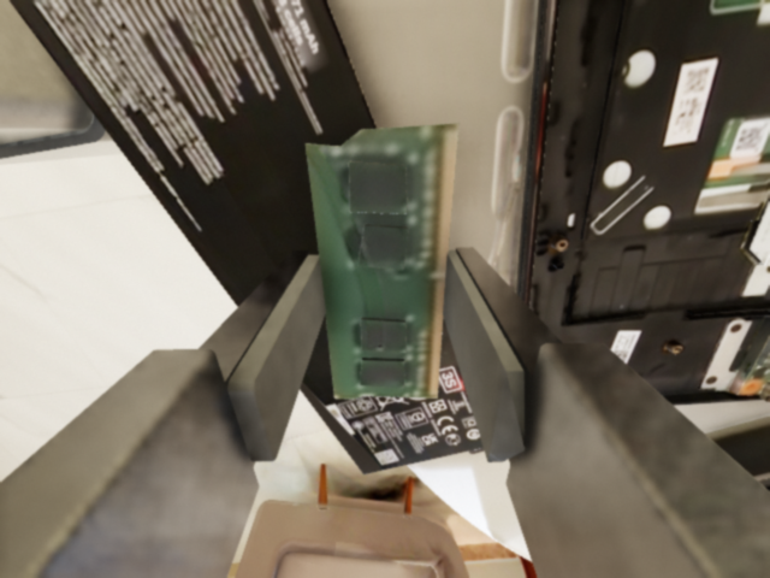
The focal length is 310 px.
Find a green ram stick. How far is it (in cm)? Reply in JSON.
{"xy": [390, 264], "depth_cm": 7.0}
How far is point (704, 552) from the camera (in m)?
0.016
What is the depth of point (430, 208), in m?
0.065
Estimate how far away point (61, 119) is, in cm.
19.2
